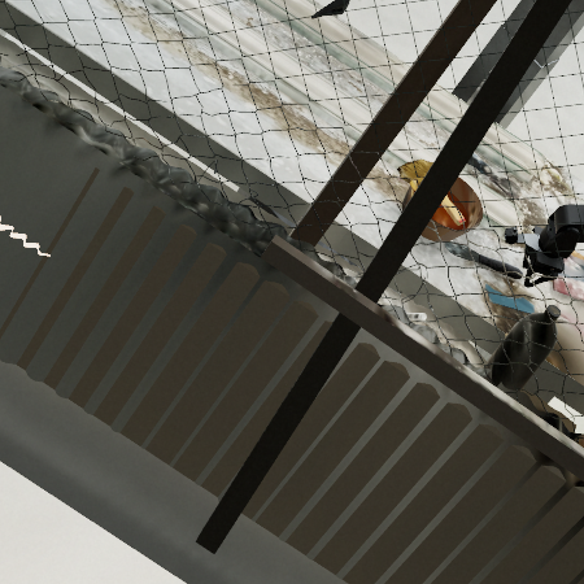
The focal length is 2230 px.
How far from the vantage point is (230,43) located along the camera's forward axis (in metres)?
4.81

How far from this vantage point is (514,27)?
5.10 m

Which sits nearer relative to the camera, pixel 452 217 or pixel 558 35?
pixel 452 217

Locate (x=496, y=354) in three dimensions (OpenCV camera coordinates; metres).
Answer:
(0.423, 0.130, 4.608)

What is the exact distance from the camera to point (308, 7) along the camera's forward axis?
16.429ft

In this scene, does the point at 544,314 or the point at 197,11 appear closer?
the point at 544,314

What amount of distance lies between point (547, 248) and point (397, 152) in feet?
1.46

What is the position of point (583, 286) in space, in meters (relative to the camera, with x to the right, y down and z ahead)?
(0.633, -0.013, 4.846)

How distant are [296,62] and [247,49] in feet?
0.39

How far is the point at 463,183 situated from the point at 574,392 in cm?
53.7

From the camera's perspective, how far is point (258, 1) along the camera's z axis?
4951mm

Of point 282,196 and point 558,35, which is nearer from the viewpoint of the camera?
point 282,196

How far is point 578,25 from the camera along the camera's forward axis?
16.464 ft

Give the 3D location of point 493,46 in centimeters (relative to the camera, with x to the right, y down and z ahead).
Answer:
(46.5, -56.6, 514.9)

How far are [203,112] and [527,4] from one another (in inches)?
38.37

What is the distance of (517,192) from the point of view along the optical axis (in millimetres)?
4954

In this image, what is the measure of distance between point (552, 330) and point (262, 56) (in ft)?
2.91

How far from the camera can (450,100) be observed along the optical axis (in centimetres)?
503.3

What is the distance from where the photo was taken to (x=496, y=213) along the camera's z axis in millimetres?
4861

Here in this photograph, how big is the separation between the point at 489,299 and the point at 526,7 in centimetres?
76.1

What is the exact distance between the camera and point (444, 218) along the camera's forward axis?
4.74 meters
